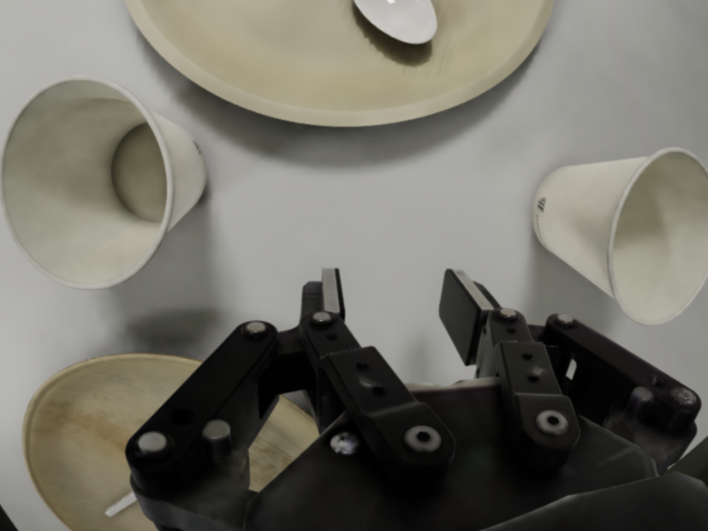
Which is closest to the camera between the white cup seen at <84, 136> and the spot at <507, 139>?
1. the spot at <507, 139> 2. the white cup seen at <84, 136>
2
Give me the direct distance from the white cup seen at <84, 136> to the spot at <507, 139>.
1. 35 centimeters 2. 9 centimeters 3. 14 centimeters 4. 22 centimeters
4
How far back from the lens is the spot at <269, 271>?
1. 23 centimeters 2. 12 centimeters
1
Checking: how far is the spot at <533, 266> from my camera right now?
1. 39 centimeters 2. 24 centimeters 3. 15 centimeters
2
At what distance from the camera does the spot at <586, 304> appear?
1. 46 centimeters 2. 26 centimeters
2
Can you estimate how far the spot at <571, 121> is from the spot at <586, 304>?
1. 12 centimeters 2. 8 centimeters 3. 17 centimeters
1
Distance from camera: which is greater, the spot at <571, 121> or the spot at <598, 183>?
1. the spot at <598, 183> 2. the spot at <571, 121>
2
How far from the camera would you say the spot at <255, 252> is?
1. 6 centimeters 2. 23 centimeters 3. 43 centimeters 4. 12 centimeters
2
